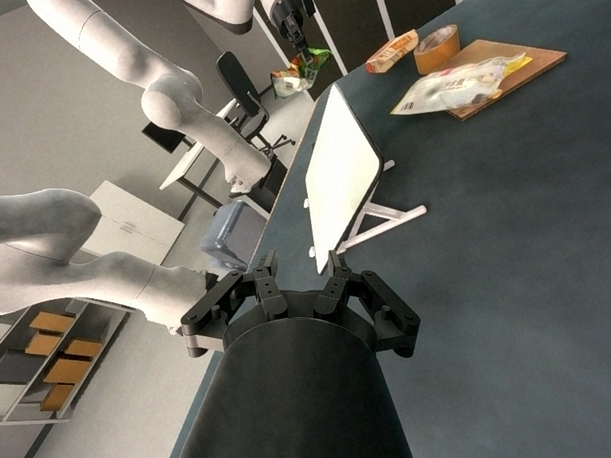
Question: which one closer to camera, the white folding stand at column 395, row 217 or the point at column 204, row 0? Answer in a sentence.
Answer: Comparing the white folding stand at column 395, row 217 and the point at column 204, row 0, the smaller distance from the camera belongs to the white folding stand at column 395, row 217.

Question: Along the viewing direction, how far away is the white board at column 344, row 184? Answer in a sentence.
Answer: Relative to the camera, the white board at column 344, row 184 sits at a depth of 297 millimeters.

Question: Compared with the point at column 291, row 91, is the point at column 301, row 361 farther from the camera?
Answer: No.

Question: how far away is the point at column 268, row 313 from the camera in this shot
Answer in a sentence.
Answer: The range from the camera to the point at column 268, row 313 is 114 millimeters.

